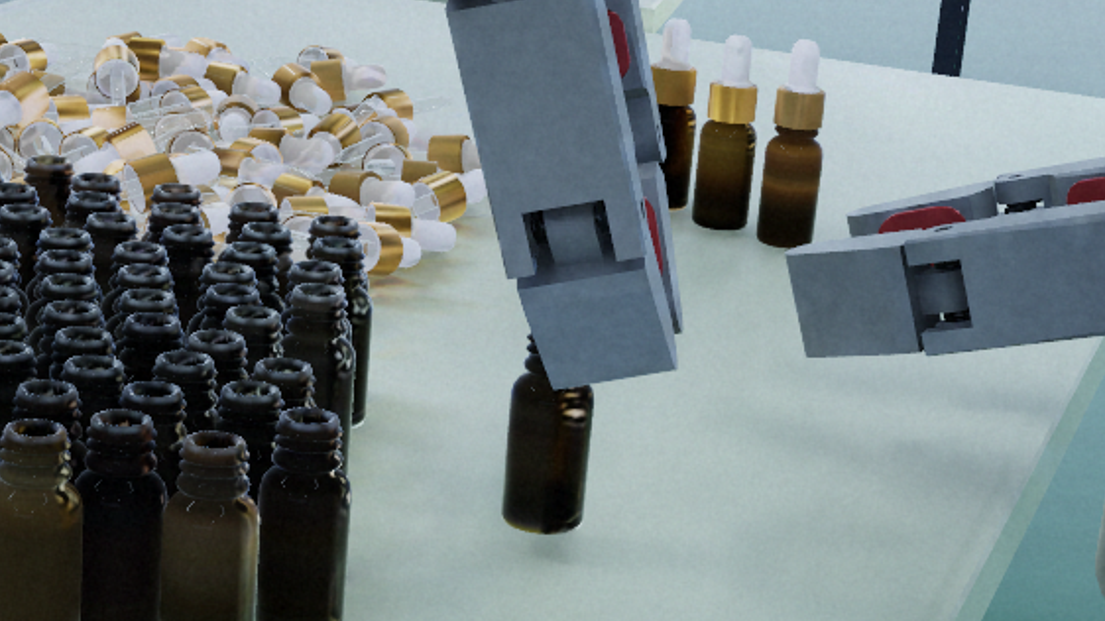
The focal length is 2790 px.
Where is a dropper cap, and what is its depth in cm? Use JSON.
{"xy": [801, 89], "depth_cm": 112.0}
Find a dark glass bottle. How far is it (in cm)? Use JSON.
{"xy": [213, 509], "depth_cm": 68.3}
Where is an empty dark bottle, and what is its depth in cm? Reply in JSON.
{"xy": [543, 488], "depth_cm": 78.3}
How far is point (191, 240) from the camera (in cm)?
85.7
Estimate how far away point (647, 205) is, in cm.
78.3
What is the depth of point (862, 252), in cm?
86.6
